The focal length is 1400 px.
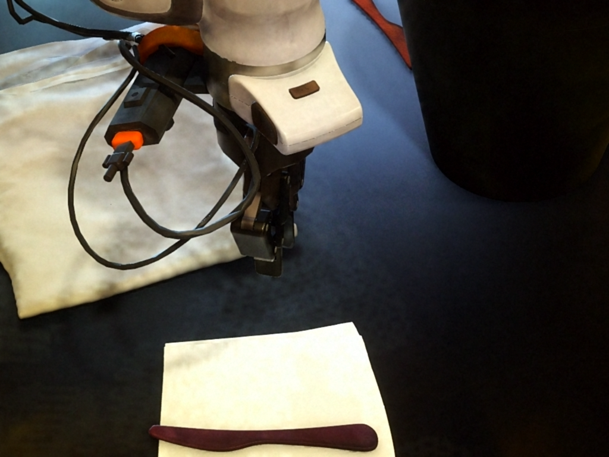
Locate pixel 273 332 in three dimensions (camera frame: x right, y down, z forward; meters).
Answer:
(-0.026, 0.087, 1.172)

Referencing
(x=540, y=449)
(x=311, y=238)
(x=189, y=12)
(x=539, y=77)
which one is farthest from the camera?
(x=311, y=238)

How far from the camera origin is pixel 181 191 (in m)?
1.29

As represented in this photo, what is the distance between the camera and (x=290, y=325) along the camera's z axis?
1.18 metres

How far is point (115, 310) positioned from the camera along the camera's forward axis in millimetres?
1197

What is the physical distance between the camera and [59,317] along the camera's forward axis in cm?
119.3

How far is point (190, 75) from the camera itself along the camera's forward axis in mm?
1026

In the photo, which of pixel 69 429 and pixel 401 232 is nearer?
pixel 69 429

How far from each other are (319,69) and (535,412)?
331mm

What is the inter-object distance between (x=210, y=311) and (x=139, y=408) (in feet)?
0.39

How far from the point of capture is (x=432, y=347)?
115.4 centimetres

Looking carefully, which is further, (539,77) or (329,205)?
(329,205)

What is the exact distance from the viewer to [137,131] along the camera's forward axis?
98.9 cm

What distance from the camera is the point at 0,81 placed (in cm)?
143.5

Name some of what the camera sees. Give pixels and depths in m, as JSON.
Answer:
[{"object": "purple knife", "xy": [212, 437], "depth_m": 1.081}]

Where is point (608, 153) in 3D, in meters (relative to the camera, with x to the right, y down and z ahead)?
(0.288, -0.071, 1.329)

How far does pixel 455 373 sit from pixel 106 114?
1.524 ft

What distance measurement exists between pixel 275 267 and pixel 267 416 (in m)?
0.12
